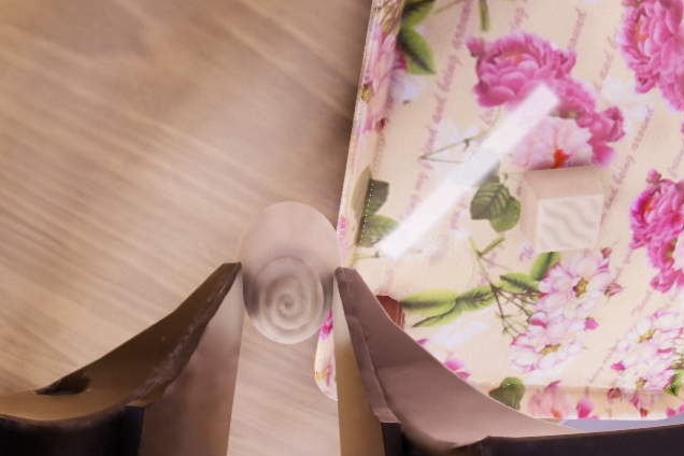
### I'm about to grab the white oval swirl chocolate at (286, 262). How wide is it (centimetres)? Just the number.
2.6

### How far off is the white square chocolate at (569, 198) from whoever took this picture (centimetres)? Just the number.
17.8

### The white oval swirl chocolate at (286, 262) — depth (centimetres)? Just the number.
13.3

